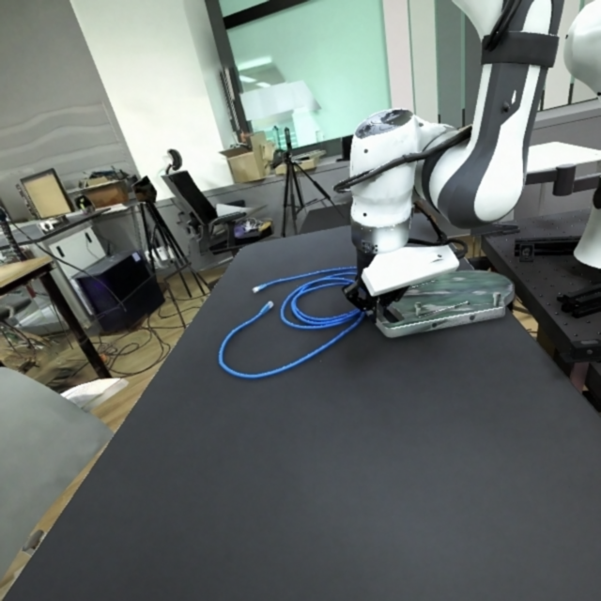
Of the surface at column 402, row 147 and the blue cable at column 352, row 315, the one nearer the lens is the surface at column 402, row 147.
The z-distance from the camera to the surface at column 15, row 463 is 688 mm.
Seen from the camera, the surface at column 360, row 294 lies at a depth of 797 mm.
